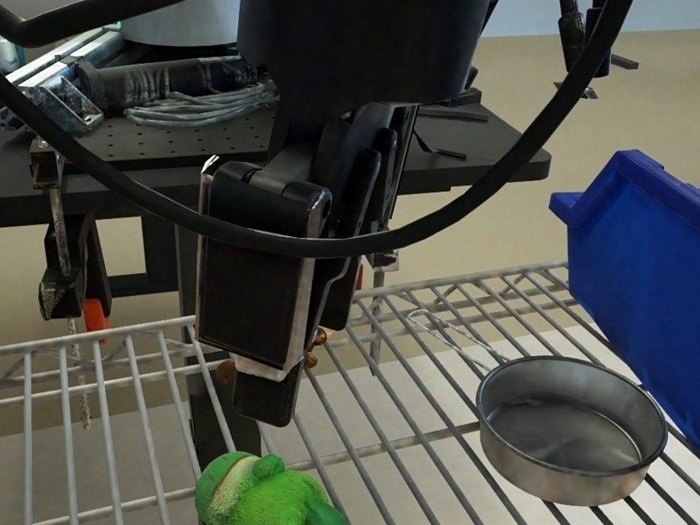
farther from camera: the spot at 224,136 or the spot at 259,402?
The spot at 224,136
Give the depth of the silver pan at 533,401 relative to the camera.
16.9 in
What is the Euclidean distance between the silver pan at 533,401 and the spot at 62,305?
14.8 in
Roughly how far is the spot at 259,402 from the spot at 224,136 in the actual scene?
18.2 in
